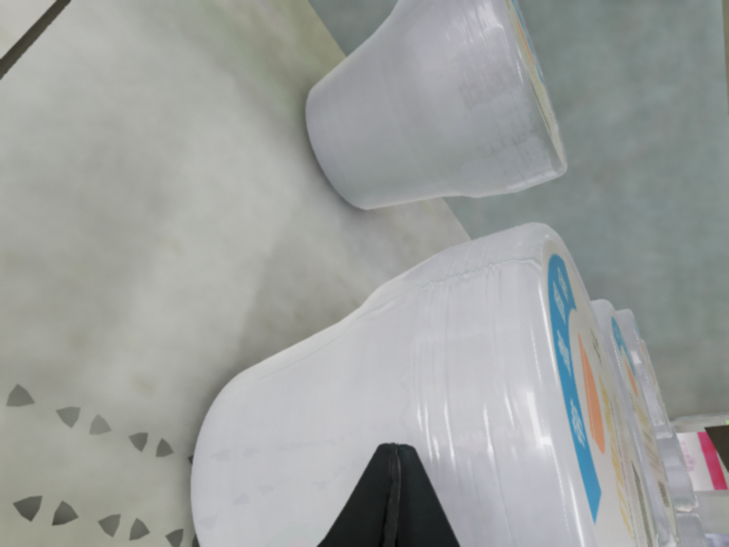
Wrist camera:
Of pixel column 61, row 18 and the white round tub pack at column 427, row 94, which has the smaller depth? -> It's pixel column 61, row 18.
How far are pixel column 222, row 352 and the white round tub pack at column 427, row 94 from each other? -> I'd say 17 cm.
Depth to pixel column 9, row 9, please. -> Its depth is about 17 cm.
